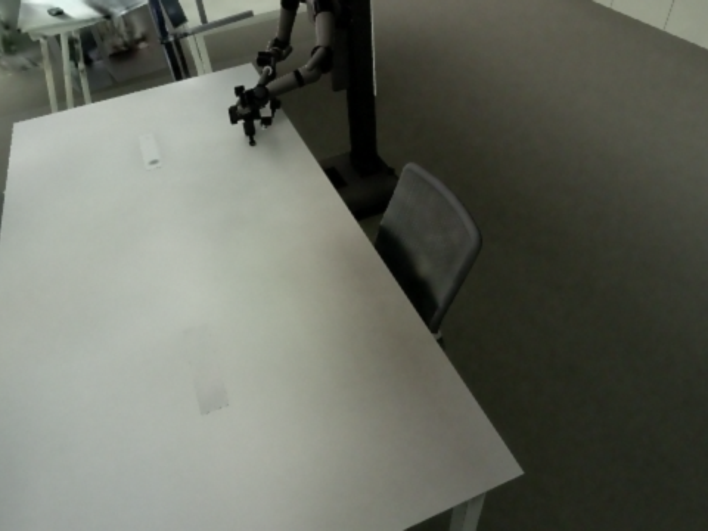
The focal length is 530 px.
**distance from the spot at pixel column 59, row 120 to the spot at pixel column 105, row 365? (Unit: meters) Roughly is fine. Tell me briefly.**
Approximately 1.6 metres.

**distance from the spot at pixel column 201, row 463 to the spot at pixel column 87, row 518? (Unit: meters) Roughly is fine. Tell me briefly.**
Approximately 0.3 metres.

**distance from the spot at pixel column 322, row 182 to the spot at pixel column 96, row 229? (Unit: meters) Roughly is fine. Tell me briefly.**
Approximately 0.9 metres.

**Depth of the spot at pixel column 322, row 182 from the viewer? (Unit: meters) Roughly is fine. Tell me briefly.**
2.0 metres from the camera.

